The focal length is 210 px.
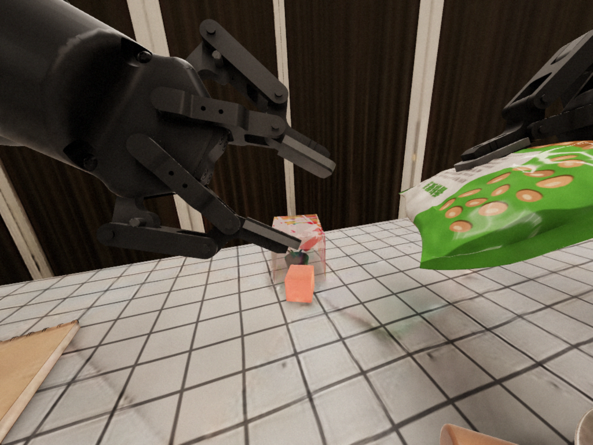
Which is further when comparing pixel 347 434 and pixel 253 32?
pixel 253 32

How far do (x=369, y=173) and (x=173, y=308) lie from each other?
2.436 feet

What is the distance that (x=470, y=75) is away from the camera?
23.41 inches

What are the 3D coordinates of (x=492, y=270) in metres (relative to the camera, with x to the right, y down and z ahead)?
(0.285, 0.070, 0.301)

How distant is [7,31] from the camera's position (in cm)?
7.7

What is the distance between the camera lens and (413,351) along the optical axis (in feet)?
0.617

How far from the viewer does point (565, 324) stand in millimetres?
206

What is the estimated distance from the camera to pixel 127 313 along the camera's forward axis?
25.8cm

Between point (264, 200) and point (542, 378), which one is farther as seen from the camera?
point (264, 200)

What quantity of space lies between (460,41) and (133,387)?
0.967 m

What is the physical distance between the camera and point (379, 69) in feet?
2.225

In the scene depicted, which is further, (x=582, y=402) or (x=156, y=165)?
(x=582, y=402)

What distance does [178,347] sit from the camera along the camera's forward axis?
0.673ft

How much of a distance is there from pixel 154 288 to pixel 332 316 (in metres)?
0.258

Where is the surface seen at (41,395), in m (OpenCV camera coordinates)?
(-0.208, 0.141, 0.169)

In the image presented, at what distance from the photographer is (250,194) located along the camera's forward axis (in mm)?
849

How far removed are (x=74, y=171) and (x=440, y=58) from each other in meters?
1.137
